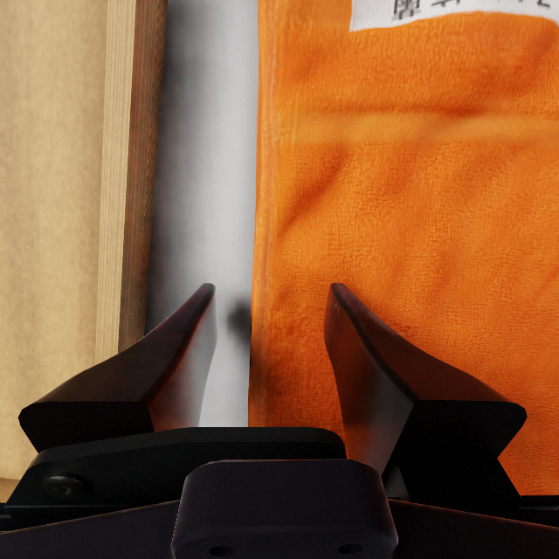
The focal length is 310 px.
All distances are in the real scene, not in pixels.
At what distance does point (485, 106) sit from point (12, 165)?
0.575ft

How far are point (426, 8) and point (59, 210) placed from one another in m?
0.15

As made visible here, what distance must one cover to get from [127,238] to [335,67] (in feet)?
0.31

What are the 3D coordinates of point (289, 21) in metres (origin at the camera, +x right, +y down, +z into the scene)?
(0.003, -0.086, 0.103)

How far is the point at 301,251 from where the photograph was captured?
120mm

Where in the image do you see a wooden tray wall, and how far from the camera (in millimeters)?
(115, 212), 103 millimeters

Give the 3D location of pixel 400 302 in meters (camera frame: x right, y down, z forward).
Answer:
(0.051, 0.010, 0.130)

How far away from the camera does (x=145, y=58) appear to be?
10.2 centimetres

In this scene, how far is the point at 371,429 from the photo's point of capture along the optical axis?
76mm

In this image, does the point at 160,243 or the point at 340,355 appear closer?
the point at 340,355

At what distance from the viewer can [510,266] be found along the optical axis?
12.9 centimetres

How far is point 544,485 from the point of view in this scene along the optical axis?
148 millimetres

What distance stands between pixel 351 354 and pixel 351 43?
10.5 centimetres

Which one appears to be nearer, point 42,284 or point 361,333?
point 361,333

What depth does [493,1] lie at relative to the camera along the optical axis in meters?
0.10

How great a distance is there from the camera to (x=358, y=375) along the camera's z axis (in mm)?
86

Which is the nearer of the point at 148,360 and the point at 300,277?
the point at 148,360

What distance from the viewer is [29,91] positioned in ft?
0.36
